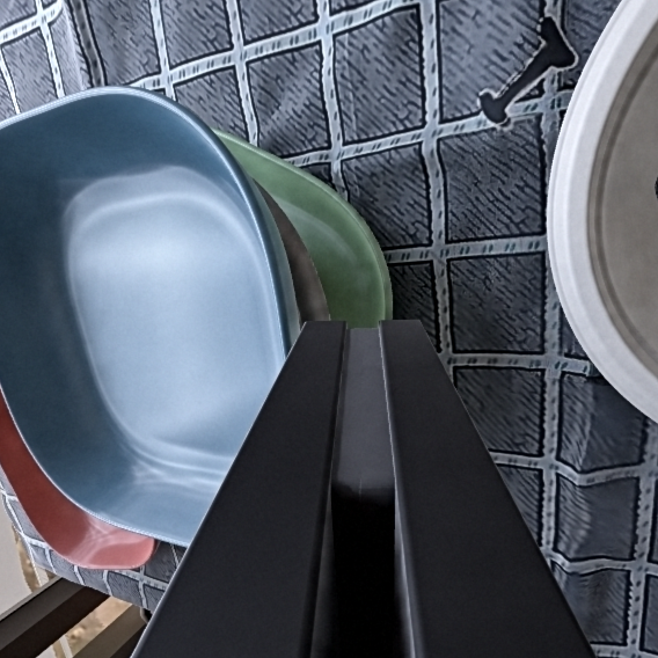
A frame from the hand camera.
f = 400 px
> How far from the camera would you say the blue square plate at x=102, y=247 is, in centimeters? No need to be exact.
~17 centimeters
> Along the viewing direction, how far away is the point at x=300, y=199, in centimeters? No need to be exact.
~17 centimeters
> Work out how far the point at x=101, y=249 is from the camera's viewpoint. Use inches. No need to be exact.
~7 inches
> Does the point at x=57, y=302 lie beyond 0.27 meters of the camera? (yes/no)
no
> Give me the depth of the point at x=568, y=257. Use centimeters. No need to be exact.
~10 centimeters
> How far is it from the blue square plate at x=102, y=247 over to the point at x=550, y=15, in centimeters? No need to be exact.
~17 centimeters
